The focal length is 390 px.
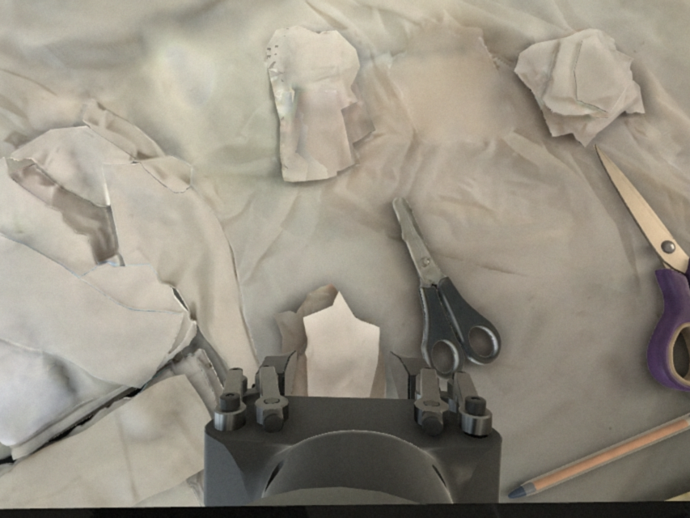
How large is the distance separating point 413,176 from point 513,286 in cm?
10.8

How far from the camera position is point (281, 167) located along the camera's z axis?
0.290 meters

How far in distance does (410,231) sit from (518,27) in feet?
0.617

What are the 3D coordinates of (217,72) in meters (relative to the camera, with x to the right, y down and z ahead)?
(-0.095, -0.138, 0.285)

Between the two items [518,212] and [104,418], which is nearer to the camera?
[104,418]

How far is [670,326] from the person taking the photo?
269 millimetres

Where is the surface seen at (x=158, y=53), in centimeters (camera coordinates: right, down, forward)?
(-13.8, -15.3, 28.4)

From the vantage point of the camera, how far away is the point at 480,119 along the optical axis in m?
0.305

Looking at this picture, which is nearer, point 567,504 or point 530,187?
point 567,504

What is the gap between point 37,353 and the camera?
218 mm

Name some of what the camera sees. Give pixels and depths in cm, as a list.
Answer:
- cut cloth [302,150]: 28.5 cm
- purple handled scissors [687,299]: 27.3 cm
- cloth offcut [27,282]: 20.8 cm
- small black handled scissors [413,237]: 28.2 cm

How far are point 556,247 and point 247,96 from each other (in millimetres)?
249

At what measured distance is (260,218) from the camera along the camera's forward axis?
287 mm

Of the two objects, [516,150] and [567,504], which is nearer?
[567,504]

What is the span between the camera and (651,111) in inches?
12.10

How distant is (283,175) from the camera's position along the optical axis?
0.286m

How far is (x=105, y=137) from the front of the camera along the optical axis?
0.264m

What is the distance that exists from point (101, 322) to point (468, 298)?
0.236 m
